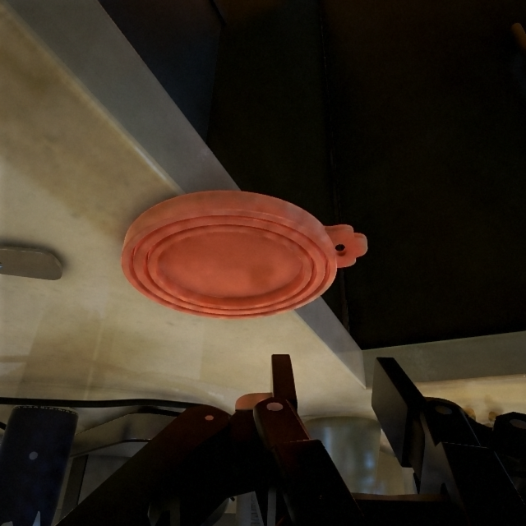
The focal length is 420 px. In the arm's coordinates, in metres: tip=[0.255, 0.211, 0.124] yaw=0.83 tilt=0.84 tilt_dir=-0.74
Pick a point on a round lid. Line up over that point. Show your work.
Round lid: at (237, 240)
Where the gripper would land: (323, 269)
Offset right in the image ≈ -0.038 m
Offset up in the image ≈ 0.021 m
Image right, in the arm's axes = (cos(yaw), sin(yaw)) = (cos(0.83), sin(0.83)) = (0.675, 0.738)
Image up, in the arm's axes = (-sin(yaw), cos(yaw)) = (-0.738, 0.675)
Move = offset right * image right + offset up * image up = -0.038 * (0.675, 0.738) + 0.021 * (-0.738, 0.675) = (-0.041, -0.014) m
New position = tip + move = (0.255, 0.211) + (-0.041, -0.014) = (0.214, 0.197) m
Length of the move = sqrt((-0.041)^2 + (-0.014)^2) = 0.043 m
Lined up to begin with (within 0.02 m)? 0.043 >= 0.02, so no
